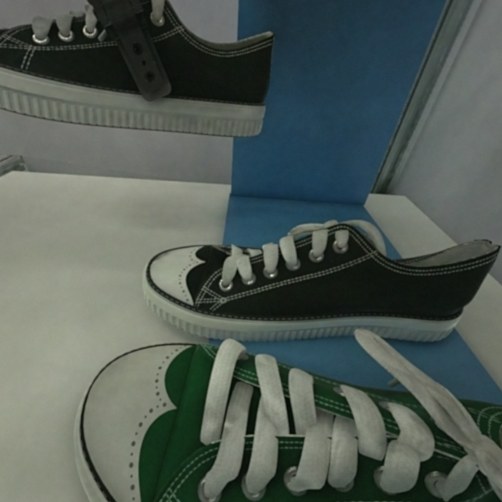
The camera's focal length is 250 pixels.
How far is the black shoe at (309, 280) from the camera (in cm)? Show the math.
Real span ≈ 23.7 cm
Endpoints: (142, 280), (483, 280)
Apparent span = 483 − 142 = 341 px
Depth = focal length × real span ÷ apparent span = 250 × 23.7 ÷ 341 = 17.4 cm
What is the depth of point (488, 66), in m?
0.307
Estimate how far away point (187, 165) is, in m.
0.506
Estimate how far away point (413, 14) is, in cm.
24.9
